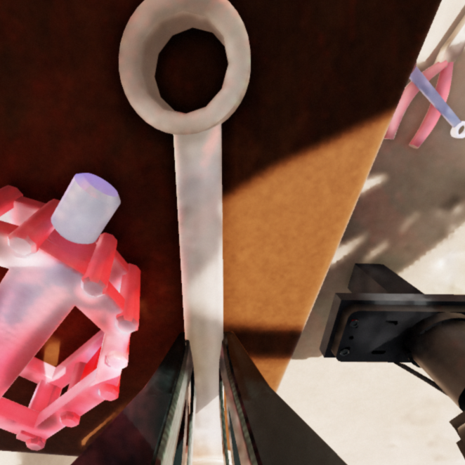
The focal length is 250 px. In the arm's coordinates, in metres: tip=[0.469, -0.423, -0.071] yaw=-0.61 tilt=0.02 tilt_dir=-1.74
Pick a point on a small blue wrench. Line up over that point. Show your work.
Small blue wrench: pixel (433, 93)
Spot straight below the gripper: (204, 330)
Error right in the image ≈ 0.252 m
Error up in the image ≈ 0.104 m
Image right, in the arm's axes = (cos(yaw), sin(yaw)) = (cos(-0.61), sin(-0.61)) = (0.820, -0.573)
Image up, in the arm's axes = (-sin(yaw), cos(yaw)) = (0.573, 0.820)
Move = error right × image right + error up × image up = 0.252 × (0.820, -0.573) + 0.104 × (0.573, 0.820) = (0.266, -0.059) m
Target = tip + move = (0.469, -0.423) + (0.266, -0.059) = (0.735, -0.482) m
Length of the move = √(0.266² + (-0.059)²) = 0.272 m
Lined up to begin with (within 0.02 m)? 0.272 ≥ 0.02, so no
